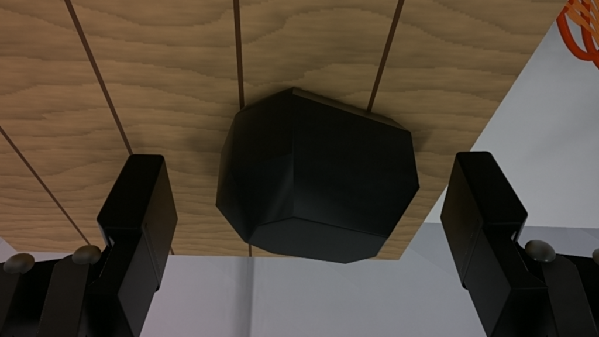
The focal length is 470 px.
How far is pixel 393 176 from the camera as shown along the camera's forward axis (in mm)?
89

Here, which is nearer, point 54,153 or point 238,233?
point 238,233

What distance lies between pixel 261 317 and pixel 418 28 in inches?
13.37

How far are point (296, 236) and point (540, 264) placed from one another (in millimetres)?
41

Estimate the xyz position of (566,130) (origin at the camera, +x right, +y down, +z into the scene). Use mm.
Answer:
(179, -25, 317)

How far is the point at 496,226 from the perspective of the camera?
0.257 ft

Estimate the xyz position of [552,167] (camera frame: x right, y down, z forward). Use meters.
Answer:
(0.190, -0.001, 0.356)

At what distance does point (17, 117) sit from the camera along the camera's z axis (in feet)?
0.33

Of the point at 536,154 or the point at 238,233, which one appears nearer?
the point at 238,233

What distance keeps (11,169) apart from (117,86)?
0.156 ft

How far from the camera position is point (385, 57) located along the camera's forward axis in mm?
86

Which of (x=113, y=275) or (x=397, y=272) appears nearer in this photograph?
(x=113, y=275)

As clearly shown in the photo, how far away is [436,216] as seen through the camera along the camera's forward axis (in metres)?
0.43

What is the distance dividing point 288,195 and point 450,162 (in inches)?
2.08

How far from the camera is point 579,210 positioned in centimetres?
41.7

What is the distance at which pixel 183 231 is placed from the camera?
150 millimetres

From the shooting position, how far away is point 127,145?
110 millimetres

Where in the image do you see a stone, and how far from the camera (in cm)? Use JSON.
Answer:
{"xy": [296, 159], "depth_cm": 8.1}
